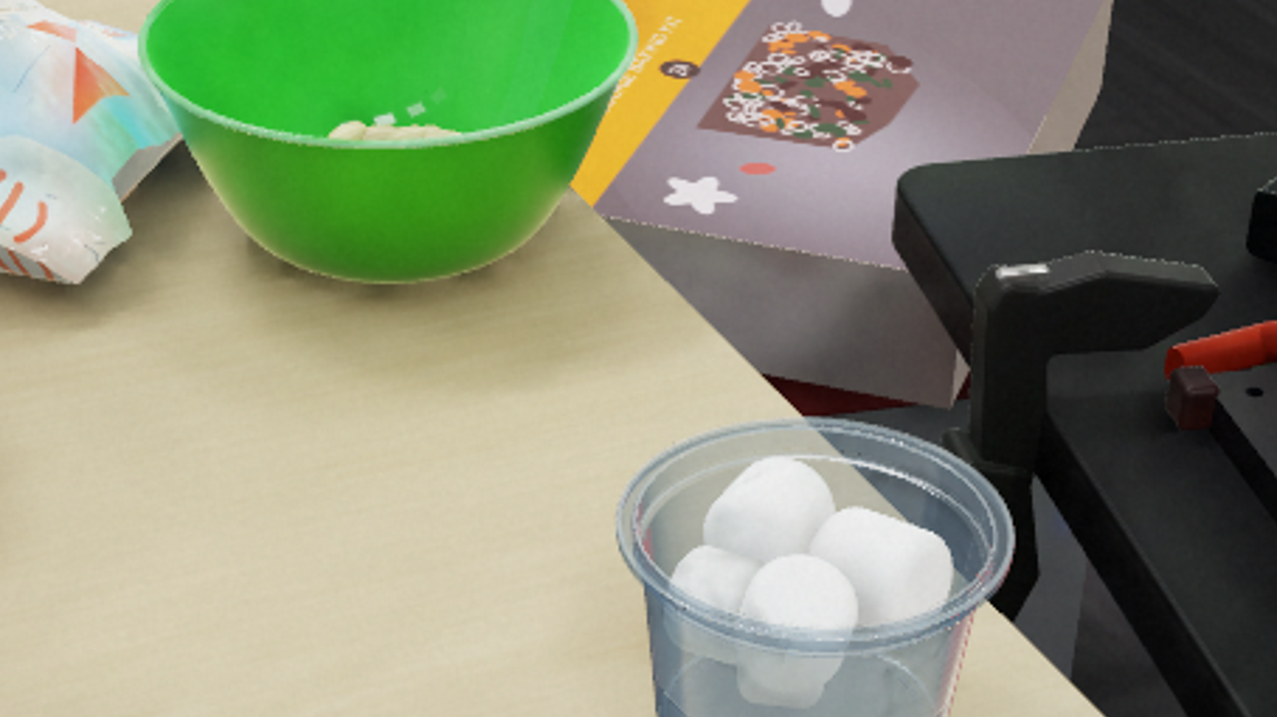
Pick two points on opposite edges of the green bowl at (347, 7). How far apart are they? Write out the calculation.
Real size ≈ 13.4 cm
Edge pixels: (168, 109), (606, 109)
Size in pixels = 606 − 168 = 438 px
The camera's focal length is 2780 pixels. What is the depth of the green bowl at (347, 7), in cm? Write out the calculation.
Depth = focal length × real size / size in pixels = 2780 × 13.4 / 438 = 85.1 cm
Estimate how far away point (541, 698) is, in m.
0.71
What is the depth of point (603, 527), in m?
0.78
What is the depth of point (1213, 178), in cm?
99.3
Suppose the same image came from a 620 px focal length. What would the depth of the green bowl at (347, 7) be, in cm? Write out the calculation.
Depth = focal length × real size / size in pixels = 620 × 13.4 / 438 = 19.0 cm
